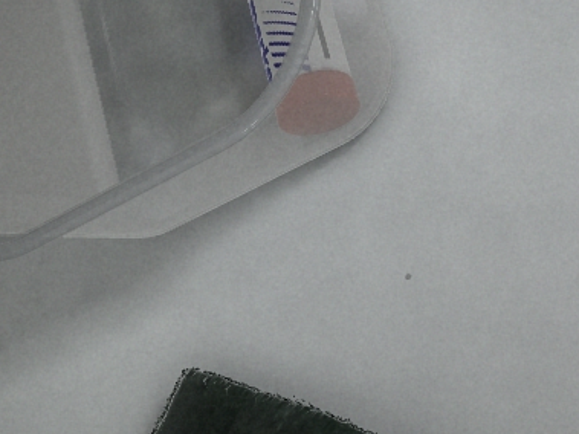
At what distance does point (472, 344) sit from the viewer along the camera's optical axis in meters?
0.216

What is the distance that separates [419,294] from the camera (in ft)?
0.738

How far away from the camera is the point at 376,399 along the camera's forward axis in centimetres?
22.6

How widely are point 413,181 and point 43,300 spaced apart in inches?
4.38

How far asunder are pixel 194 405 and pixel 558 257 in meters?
0.082

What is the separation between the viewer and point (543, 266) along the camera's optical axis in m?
0.211

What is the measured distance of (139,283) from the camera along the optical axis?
0.268m

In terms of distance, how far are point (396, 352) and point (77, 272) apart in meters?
0.097

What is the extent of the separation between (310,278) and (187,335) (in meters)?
0.037

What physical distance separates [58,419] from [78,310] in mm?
28

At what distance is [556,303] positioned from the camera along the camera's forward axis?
20.8cm

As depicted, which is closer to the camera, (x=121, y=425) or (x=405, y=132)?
(x=405, y=132)

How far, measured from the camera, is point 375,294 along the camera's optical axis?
0.231 m

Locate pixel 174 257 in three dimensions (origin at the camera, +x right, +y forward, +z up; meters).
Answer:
(-0.028, 0.264, -0.010)

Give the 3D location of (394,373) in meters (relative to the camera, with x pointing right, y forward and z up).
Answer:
(0.023, 0.225, -0.034)

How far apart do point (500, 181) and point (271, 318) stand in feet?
0.207

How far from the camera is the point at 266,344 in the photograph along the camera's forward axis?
244mm

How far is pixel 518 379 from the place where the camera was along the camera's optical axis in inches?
8.24

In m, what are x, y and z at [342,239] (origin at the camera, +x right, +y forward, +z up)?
(0.012, 0.238, -0.005)
